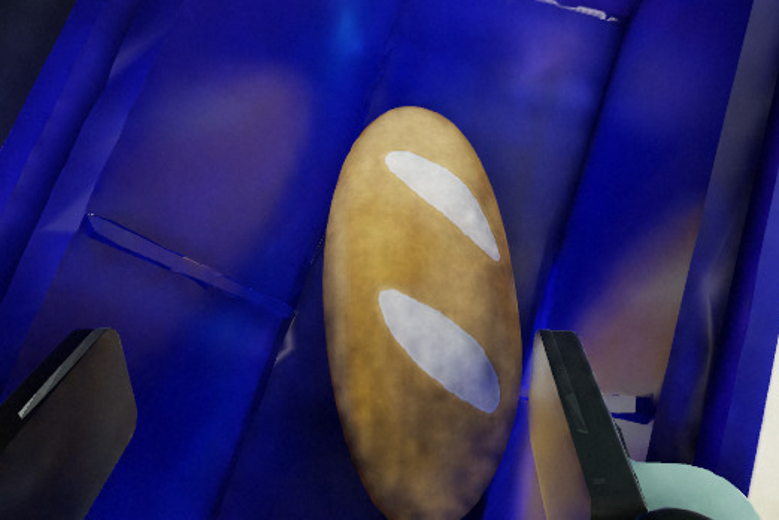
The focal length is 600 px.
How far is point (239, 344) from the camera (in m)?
0.195
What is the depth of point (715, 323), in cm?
10.4
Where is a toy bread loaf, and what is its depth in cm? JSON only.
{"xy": [448, 350], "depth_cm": 17.7}
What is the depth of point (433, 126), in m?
0.204
